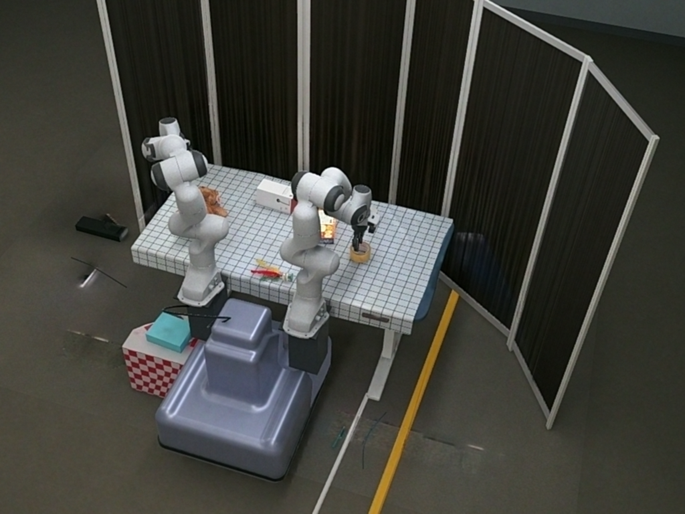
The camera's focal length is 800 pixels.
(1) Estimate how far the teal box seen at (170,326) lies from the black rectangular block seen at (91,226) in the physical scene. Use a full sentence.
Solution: The estimated distance from the teal box seen at (170,326) to the black rectangular block seen at (91,226) is 1.32 meters.
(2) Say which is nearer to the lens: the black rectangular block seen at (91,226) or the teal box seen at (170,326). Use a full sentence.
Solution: Between the black rectangular block seen at (91,226) and the teal box seen at (170,326), the one more in the foreground is the teal box.
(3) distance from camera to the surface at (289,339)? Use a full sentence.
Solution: The depth of the surface at (289,339) is 3.56 meters.
